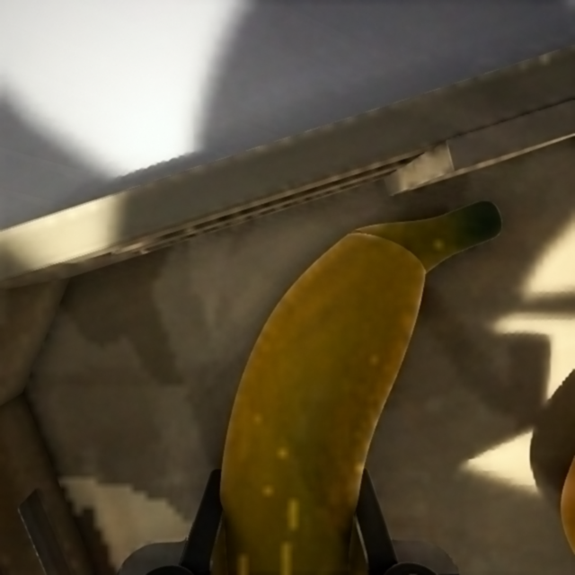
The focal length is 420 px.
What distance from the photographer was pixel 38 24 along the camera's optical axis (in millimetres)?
120

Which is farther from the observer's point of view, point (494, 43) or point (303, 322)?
point (494, 43)

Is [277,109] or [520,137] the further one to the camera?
[277,109]

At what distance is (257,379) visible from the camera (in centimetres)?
9.1

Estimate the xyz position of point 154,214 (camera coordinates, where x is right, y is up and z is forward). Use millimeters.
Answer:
(-24, 13, 74)

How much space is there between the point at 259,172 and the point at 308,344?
3.6 centimetres

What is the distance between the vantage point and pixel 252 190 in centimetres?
7.3

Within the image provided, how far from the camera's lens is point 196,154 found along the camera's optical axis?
124 mm

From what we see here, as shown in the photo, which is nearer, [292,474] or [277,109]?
[292,474]

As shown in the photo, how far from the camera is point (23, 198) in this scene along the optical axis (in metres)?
0.126

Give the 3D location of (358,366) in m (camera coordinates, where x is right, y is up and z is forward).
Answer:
(0.015, -0.016, 0.085)

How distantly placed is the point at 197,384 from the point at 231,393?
1.1cm

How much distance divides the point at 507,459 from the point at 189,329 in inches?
4.21

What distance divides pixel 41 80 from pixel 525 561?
0.694ft

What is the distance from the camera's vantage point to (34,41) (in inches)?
4.74

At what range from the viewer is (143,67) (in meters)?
0.121

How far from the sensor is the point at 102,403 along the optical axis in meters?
0.128
